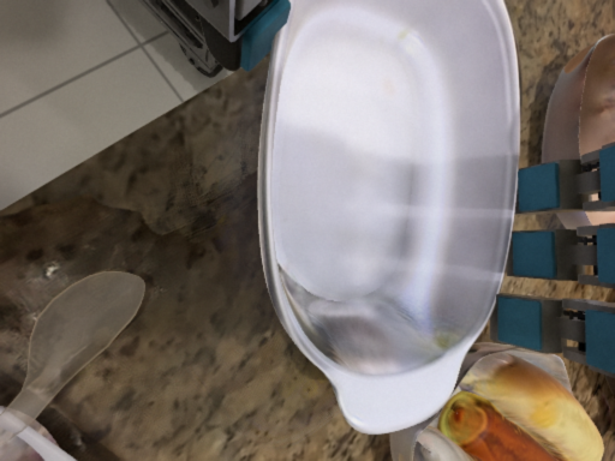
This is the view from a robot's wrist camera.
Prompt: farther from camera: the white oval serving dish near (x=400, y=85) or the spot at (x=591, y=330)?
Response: Farther: the white oval serving dish near (x=400, y=85)

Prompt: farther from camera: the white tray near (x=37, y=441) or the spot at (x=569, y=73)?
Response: Farther: the spot at (x=569, y=73)

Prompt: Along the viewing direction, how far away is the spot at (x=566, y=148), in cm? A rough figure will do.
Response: Looks like 22 cm.

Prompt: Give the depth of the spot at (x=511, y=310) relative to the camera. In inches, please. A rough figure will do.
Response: It's about 6 in away.

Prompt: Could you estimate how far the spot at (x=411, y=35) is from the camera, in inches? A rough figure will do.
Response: Roughly 7 in.

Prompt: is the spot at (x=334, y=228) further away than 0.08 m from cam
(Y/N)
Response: Y.

